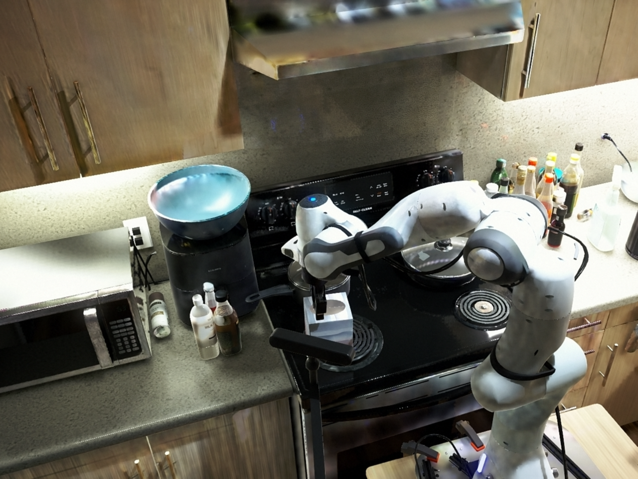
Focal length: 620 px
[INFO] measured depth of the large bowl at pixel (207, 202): 1.91 meters.
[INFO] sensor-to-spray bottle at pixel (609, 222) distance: 2.07 meters.
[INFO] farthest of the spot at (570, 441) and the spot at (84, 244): The spot at (84, 244).
